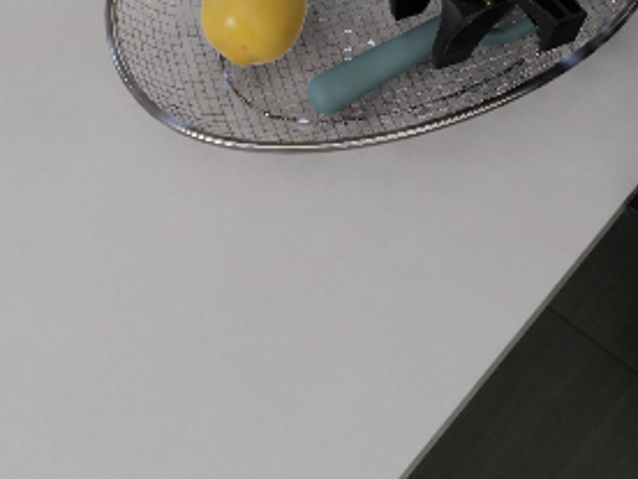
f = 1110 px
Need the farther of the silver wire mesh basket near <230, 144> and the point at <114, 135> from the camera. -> The point at <114, 135>.
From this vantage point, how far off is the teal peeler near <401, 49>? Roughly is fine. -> Estimated at 24 inches.
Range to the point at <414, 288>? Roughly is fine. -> 23 inches from the camera.
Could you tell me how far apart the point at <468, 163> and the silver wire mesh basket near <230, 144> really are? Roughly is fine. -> About 5 inches, straight-line.
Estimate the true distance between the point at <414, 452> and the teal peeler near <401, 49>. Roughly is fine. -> Best guess: 9 inches.
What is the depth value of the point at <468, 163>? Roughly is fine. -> Somewhere near 24 inches.
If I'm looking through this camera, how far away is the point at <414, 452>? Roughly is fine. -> About 22 inches.
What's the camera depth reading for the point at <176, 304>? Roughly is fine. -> That's 24 inches.
